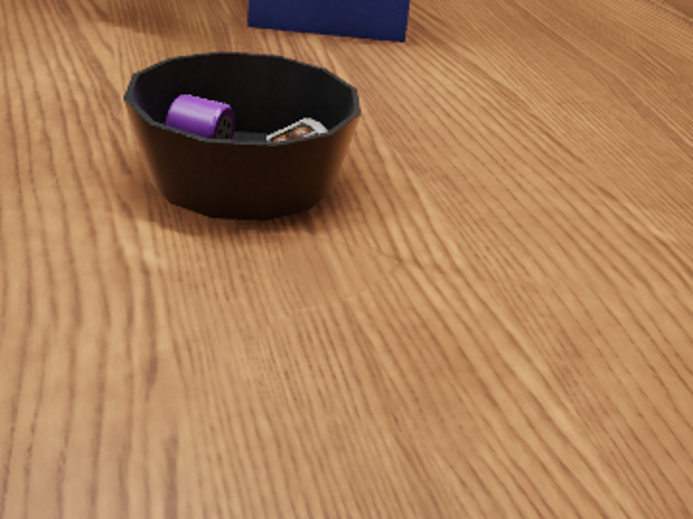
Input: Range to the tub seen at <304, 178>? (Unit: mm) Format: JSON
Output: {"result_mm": 490}
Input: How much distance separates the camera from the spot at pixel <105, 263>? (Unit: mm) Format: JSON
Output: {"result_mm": 453}
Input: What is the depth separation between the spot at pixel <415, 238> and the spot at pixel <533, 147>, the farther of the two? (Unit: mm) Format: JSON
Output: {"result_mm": 110}
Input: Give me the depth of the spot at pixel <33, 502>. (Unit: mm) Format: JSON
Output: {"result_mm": 327}
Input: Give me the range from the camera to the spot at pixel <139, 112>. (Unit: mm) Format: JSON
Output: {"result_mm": 480}
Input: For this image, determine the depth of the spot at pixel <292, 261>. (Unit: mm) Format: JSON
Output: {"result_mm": 469}
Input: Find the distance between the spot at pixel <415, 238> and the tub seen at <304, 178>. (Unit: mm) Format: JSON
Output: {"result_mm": 67}
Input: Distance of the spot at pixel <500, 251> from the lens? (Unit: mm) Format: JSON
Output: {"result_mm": 494}
